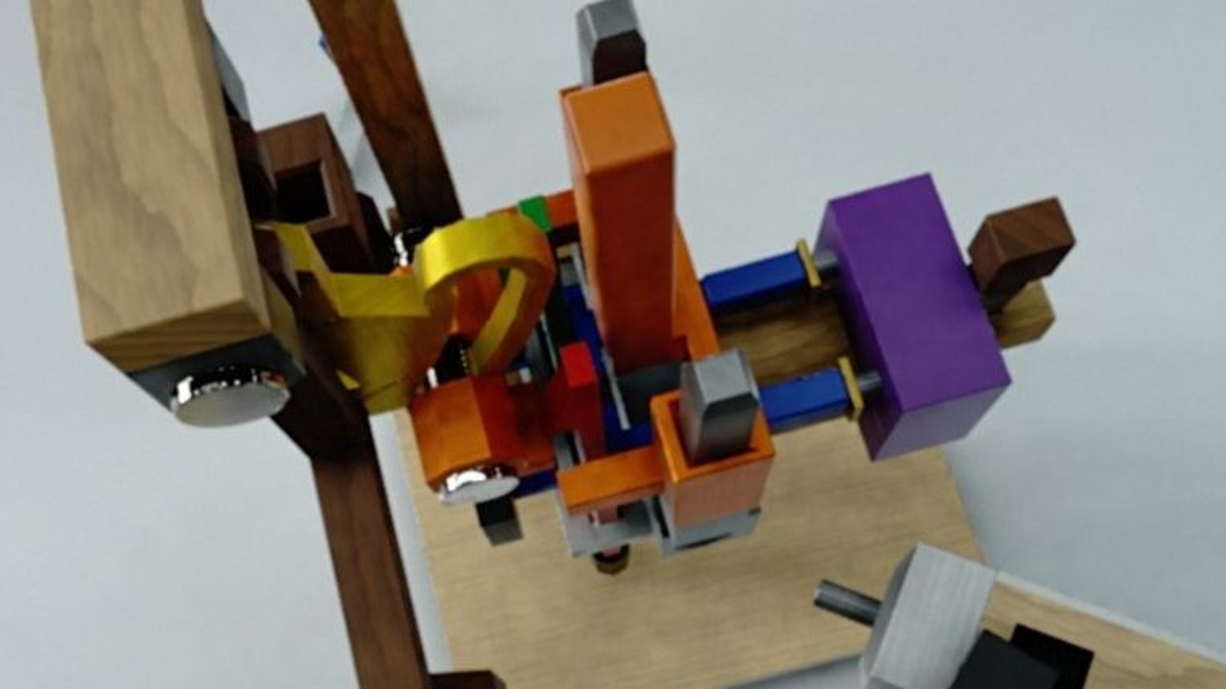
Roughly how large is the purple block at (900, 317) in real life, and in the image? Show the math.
Physical size: about 6.5 cm
Edge pixels: (857, 191), (944, 442)
Size in pixels = sqrt((944 - 857)^2 + (442 - 191)^2) = 266 px
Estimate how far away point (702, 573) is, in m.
0.419
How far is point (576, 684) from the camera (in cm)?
41.4
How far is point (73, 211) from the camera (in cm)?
16.0
